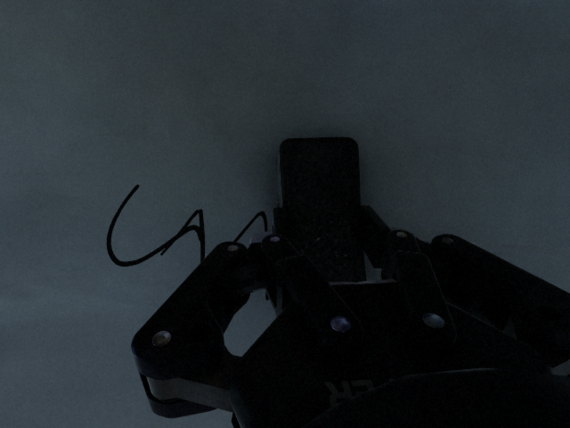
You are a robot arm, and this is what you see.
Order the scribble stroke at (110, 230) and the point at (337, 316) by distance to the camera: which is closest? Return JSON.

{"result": "point at (337, 316)"}

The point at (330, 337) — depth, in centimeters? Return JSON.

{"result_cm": 7.0}

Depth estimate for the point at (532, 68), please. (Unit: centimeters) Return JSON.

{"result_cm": 21.4}

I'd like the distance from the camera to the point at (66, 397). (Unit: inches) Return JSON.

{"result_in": 6.9}

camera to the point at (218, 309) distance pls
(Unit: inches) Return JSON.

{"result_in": 4.0}

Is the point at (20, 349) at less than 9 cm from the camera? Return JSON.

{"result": false}

